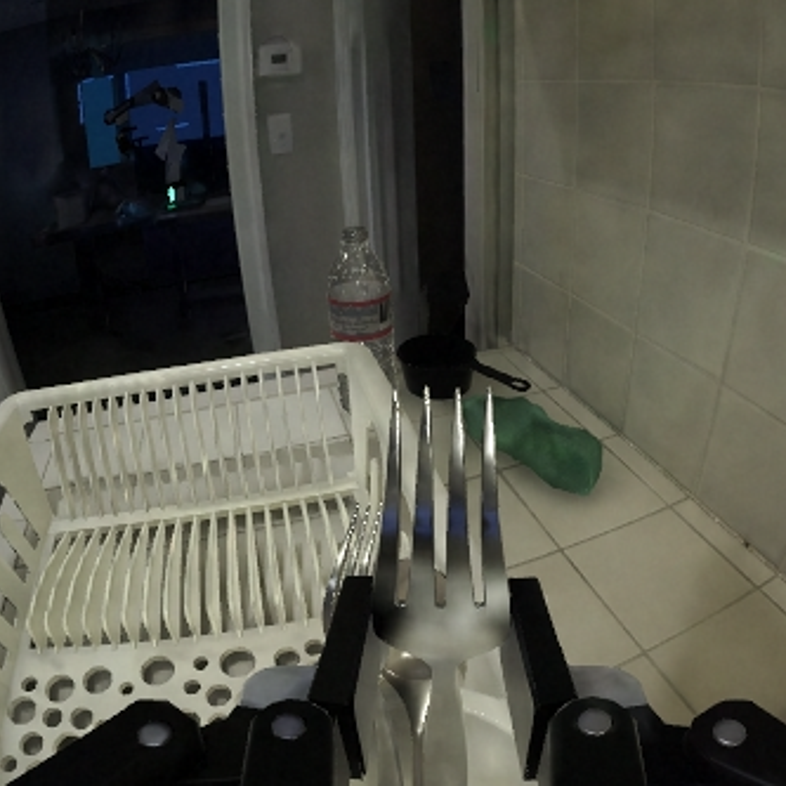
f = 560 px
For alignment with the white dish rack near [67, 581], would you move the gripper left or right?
Left.

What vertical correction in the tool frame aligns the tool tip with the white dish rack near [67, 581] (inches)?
Down by 6.3 inches.

